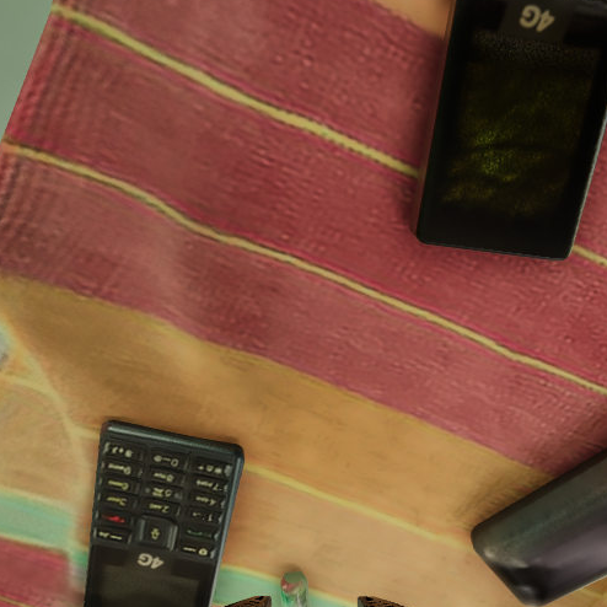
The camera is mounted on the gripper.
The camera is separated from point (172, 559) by 21.6 cm.
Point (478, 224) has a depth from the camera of 17.3 cm.
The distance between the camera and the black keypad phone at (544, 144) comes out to 16.7 cm.
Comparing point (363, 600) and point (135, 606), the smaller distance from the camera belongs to point (363, 600).
